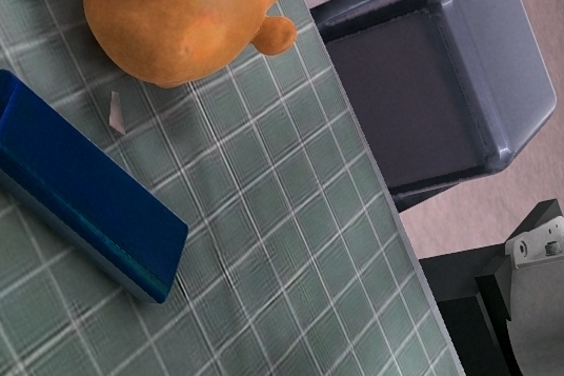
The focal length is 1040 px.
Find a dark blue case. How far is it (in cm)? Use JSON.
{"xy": [26, 154], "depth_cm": 56.1}
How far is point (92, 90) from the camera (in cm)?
65.3
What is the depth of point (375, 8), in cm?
106.8
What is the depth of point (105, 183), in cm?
60.3
